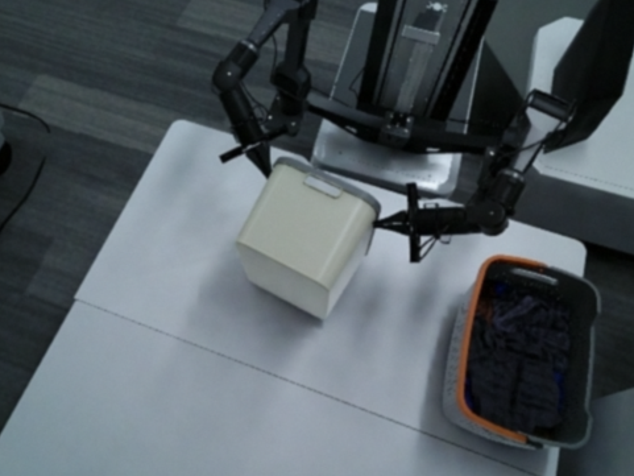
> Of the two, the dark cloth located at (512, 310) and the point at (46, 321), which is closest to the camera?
The dark cloth located at (512, 310)
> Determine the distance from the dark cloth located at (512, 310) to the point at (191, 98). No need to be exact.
1.8 m
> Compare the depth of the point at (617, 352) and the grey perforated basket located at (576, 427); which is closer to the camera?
The grey perforated basket located at (576, 427)
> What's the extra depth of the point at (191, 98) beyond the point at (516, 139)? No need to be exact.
1.2 m
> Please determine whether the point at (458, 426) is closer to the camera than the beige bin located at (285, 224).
No
